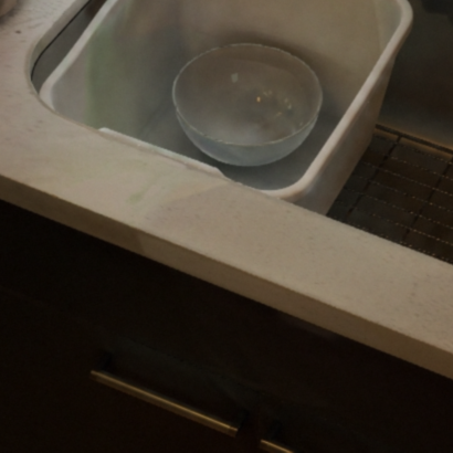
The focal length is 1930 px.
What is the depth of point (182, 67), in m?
2.205
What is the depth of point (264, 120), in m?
2.247
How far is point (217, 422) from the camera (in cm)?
195.9
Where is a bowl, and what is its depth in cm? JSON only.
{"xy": [273, 108], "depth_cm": 225.2}
